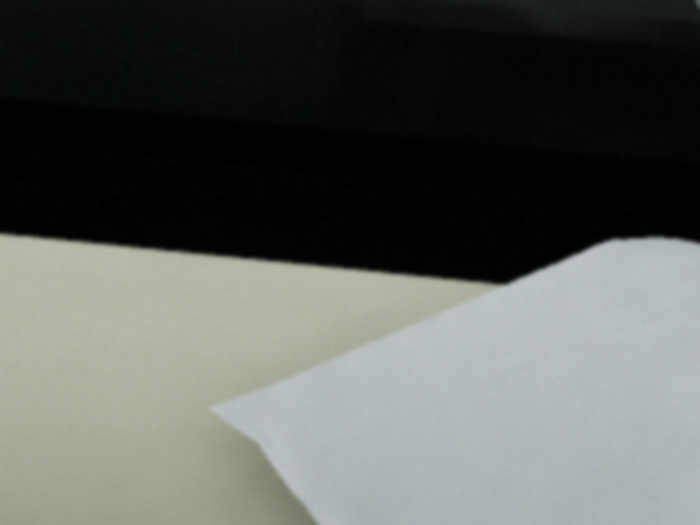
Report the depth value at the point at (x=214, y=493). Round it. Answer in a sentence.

The camera depth at the point at (x=214, y=493) is 0.59 m.

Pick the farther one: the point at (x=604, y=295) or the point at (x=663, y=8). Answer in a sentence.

When the point at (x=604, y=295) and the point at (x=663, y=8) are compared by camera distance, the farther is the point at (x=663, y=8).

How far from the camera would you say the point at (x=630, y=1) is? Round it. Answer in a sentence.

The point at (x=630, y=1) lies at roughly 0.70 m from the camera.

